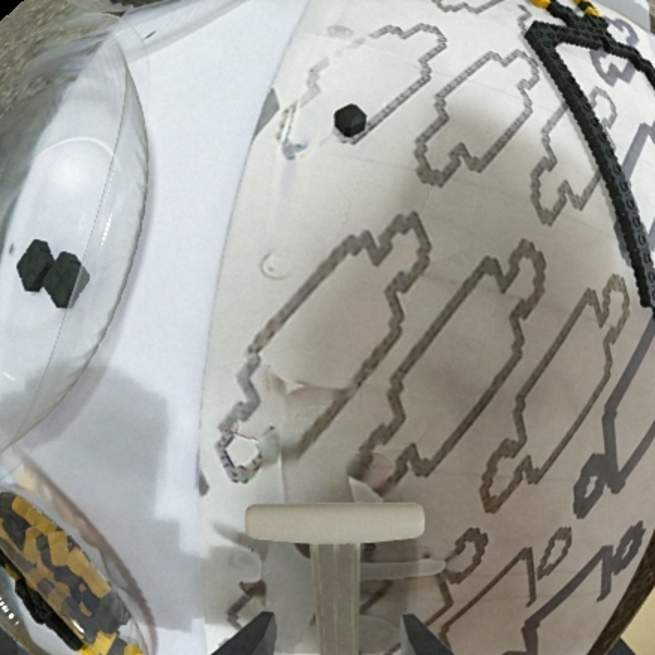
The actual distance between pixel (501, 196) and the clear bowl seen at (29, 174) is close to 19.9 cm.
In the real scene, the black block seen at (32, 268) and pixel (132, 293) are separated by 4.9 cm, point to point.
In the real scene, pixel (636, 446) and pixel (400, 57) are separated by 17.8 cm, point to point.
The depth of the black block seen at (32, 268) is 9.9 cm.
The distance of pixel (47, 269) from pixel (77, 428) is about 6.2 cm.
In this image, the depth of pixel (400, 57) is roughly 10.4 cm.
From the lens, pixel (77, 428) is about 10.7 cm away.
